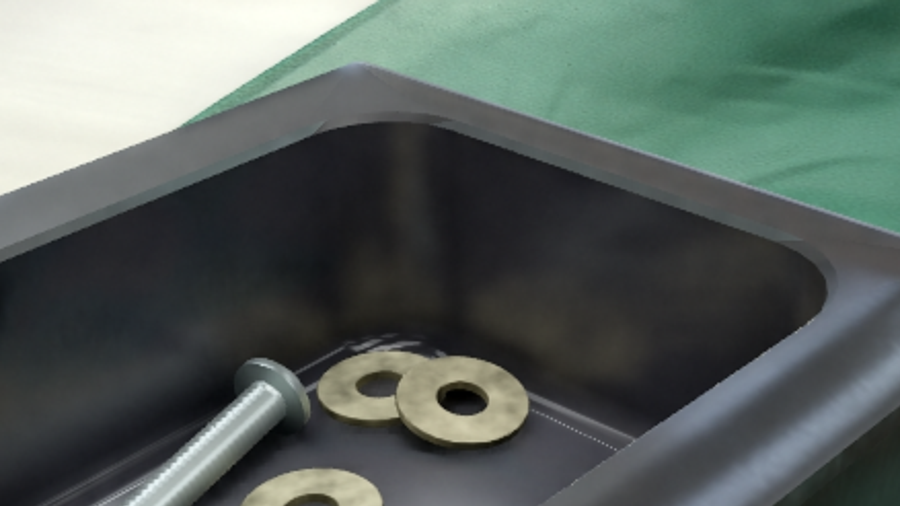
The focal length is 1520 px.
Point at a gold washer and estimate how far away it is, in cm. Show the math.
Location: (428, 424)
Endpoints: (396, 392), (528, 414)
Apparent span = √((528 - 396)² + (414 - 392)²) = 134 px
Physical span ≈ 1.7 cm
Distance from the camera = focal length × physical span / apparent span = 1520 × 1.7 / 134 = 19.3 cm
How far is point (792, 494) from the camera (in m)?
0.13
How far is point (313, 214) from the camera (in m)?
0.20
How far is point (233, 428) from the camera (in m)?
0.19
